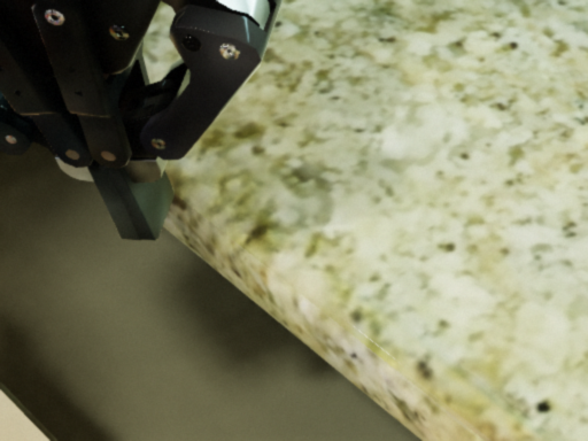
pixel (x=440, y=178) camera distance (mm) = 394
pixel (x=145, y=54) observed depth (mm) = 445
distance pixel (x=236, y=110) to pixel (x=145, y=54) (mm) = 51
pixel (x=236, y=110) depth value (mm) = 421
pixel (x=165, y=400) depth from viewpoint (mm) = 535
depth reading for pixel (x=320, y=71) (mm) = 434
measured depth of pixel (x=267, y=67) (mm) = 437
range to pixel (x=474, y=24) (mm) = 450
